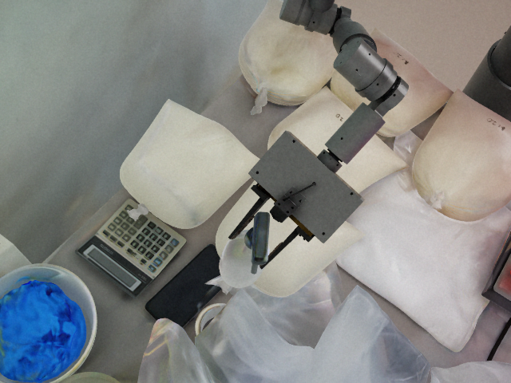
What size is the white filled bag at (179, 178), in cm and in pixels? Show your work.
True size ~ 21.8 cm
Opposite edges: (154, 215), (219, 123)
Size in the image = sqrt((219 - 154)**2 + (215 - 123)**2) = 113 px
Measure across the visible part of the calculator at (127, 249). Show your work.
True size ~ 15.4 cm
Opposite edges: (106, 277), (154, 216)
Size in the image = sqrt((154 - 106)**2 + (277 - 216)**2) = 78 px
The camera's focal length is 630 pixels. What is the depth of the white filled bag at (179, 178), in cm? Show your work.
Depth = focal length * true size / size in the image = 630 * 21.8 / 113 = 121.5 cm
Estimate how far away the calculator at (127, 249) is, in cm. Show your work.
Depth = focal length * true size / size in the image = 630 * 15.4 / 78 = 124.4 cm
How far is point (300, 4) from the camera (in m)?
1.16
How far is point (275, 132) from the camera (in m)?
1.27
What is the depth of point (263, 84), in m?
1.35
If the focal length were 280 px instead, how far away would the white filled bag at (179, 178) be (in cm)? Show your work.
Depth = focal length * true size / size in the image = 280 * 21.8 / 113 = 54.0 cm
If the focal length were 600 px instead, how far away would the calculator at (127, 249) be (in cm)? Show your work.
Depth = focal length * true size / size in the image = 600 * 15.4 / 78 = 118.5 cm
